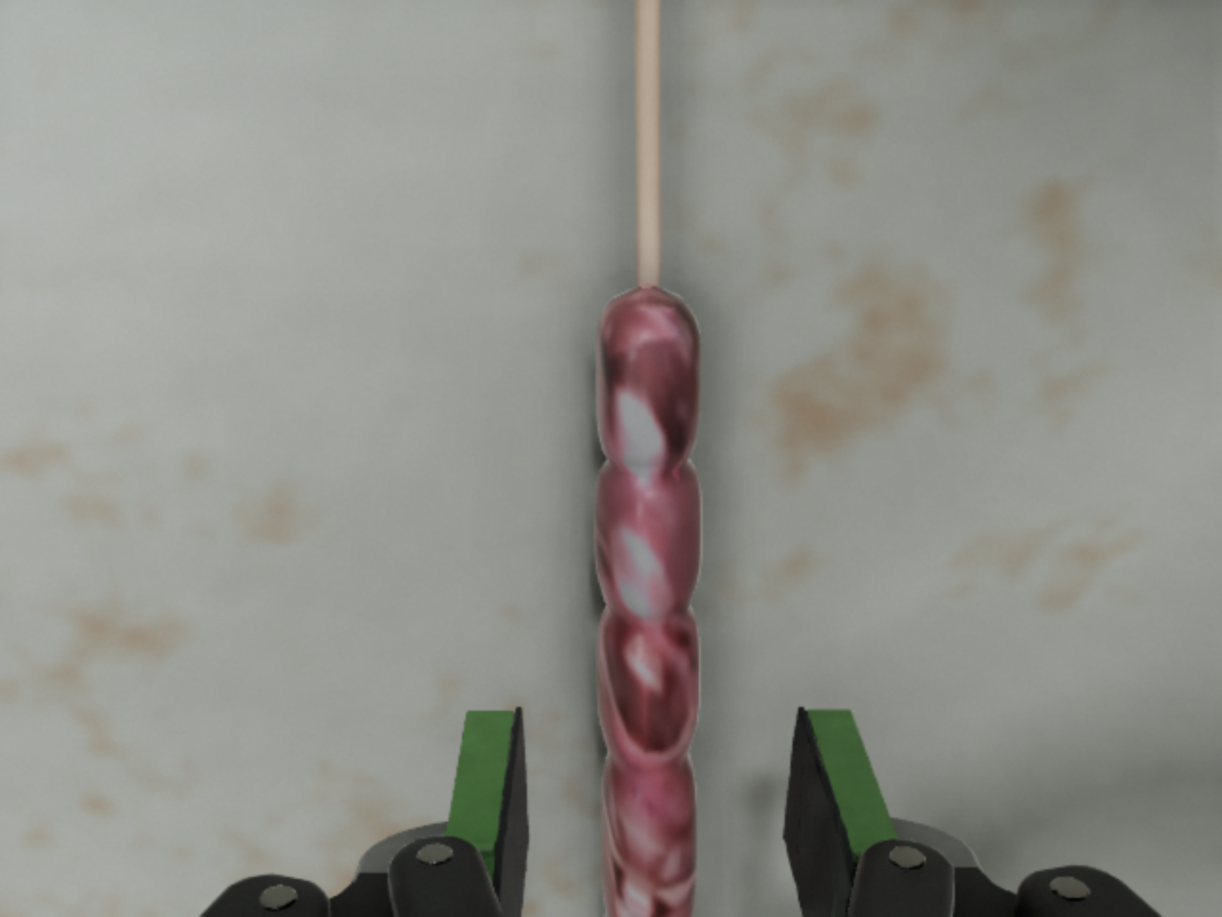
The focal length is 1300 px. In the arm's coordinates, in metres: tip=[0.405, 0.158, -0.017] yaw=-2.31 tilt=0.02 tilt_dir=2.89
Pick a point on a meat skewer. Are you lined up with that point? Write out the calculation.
Meat skewer: pixel (653, 694)
Going straight down, the gripper lands at: (653, 711)
Error right in the picture: about 0.000 m
Error up in the picture: about 0.003 m
Picture right, in the arm's axes = (cos(yaw), sin(yaw)) = (cos(-2.31), sin(-2.31)) = (-0.674, -0.739)
Picture up, in the arm's axes = (-sin(yaw), cos(yaw)) = (0.739, -0.674)
Move = error right * picture right + error up * picture up = 0.000 * (-0.674, -0.739) + 0.003 * (0.739, -0.674) = (0.002, -0.002) m
New position = tip + move = (0.405, 0.158) + (0.002, -0.002) = (0.407, 0.156) m
Length of the move = sqrt(0.002^2 + (-0.002)^2) = 0.003 m
Lined up (within 0.02 m)? 0.003 < 0.02, so yes
